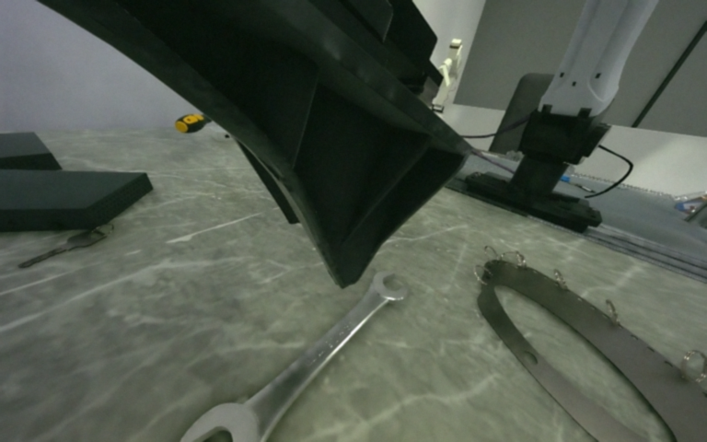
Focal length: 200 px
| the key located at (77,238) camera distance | 195 millimeters. |
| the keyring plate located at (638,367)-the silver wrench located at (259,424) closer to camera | The silver wrench. |
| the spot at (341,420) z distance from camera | 111 millimeters. |
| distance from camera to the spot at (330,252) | 78 millimeters. |
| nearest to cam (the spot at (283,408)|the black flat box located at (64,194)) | The spot at (283,408). |
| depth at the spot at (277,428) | 105 millimeters. |
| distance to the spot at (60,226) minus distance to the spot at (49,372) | 86 millimeters. |
